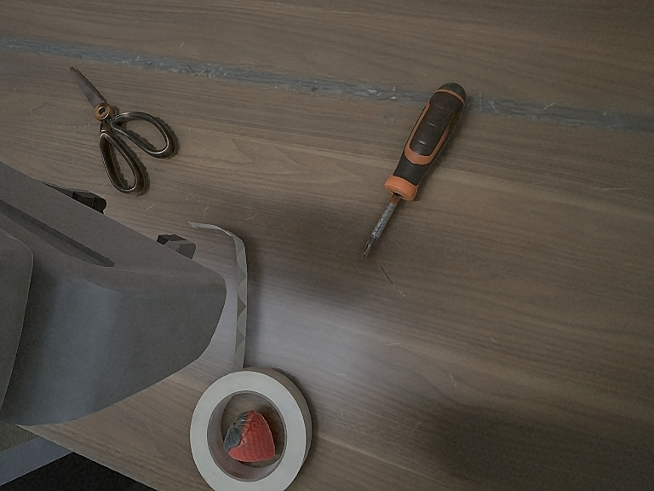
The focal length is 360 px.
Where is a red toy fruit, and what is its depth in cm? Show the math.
Position in the image: (258, 443)
Edge pixels: (224, 438), (271, 433)
Size in pixels = √((271 − 224)² + (438 − 433)²) = 47 px
Physical size ≈ 4.3 cm
Distance = focal length × physical size ÷ size in pixels = 360 × 4.3 ÷ 47 = 32.9 cm
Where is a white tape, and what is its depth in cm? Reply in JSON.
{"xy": [270, 382], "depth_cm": 34.4}
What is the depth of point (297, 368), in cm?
36.6
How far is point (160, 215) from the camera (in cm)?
42.3
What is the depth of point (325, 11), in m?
0.424
